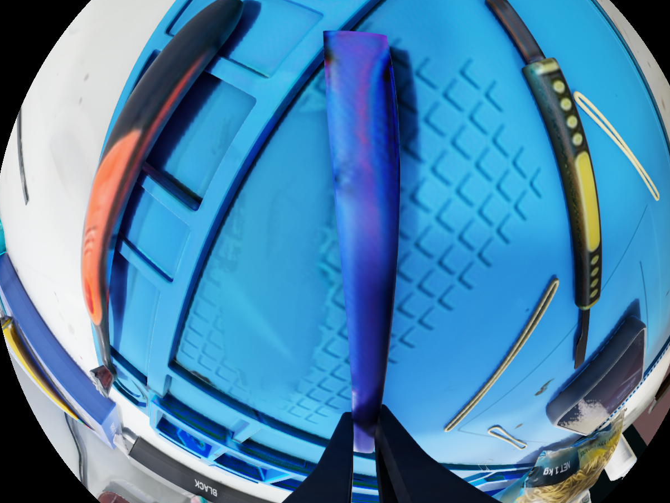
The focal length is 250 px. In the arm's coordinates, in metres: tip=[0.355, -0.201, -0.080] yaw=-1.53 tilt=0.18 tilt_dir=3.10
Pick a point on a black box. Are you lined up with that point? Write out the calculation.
Black box: at (208, 481)
Spot straight below the gripper: (363, 409)
Error right in the picture ≈ -0.147 m
Error up in the picture ≈ -0.187 m
Picture right, in the arm's axes = (cos(yaw), sin(yaw)) = (cos(-1.53), sin(-1.53)) = (0.041, -0.999)
Picture up, in the arm's axes = (-sin(yaw), cos(yaw)) = (0.999, 0.041)
Move = error right × picture right + error up × picture up = -0.147 × (0.041, -0.999) + (-0.187) × (0.999, 0.041) = (-0.193, 0.139) m
New position = tip + move = (0.355, -0.201) + (-0.193, 0.139) = (0.162, -0.062) m
Distance to move = √((-0.193)² + 0.139²) = 0.238 m
Lined up (within 0.02 m)? 0.238 ≥ 0.02, so no
